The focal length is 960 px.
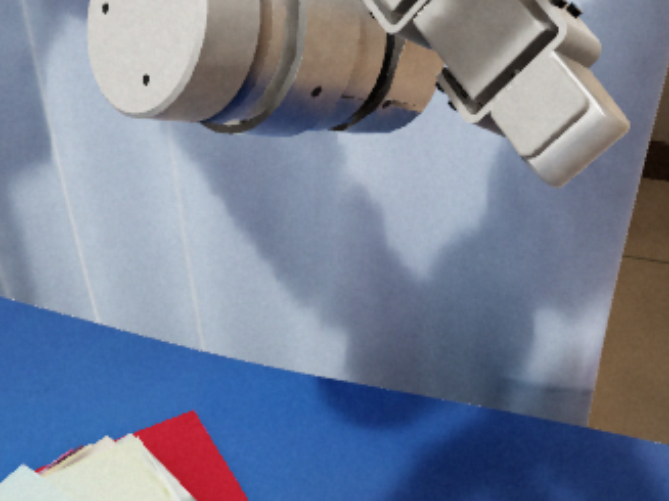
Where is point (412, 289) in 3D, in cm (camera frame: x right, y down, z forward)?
(5.7, 3.1, 76.4)

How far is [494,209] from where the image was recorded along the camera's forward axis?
691 millimetres

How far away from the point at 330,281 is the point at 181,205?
0.14 meters

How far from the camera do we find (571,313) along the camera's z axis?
0.72 m

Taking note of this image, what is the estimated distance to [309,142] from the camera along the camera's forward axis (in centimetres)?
71.4

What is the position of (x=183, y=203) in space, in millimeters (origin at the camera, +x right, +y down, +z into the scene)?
(-123, -38, 768)

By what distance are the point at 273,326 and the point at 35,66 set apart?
299mm

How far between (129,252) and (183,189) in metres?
0.11

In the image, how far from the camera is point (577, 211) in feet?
2.20

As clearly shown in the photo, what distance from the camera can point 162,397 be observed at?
0.70 meters

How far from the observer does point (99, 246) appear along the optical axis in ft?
2.69

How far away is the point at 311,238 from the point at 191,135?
5.01 inches

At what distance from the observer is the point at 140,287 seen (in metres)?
0.86

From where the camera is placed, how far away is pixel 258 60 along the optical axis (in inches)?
14.53

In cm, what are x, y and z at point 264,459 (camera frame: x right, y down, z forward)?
(-4.8, 14.5, 65.7)

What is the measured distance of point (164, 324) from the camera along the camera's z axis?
2.913 ft
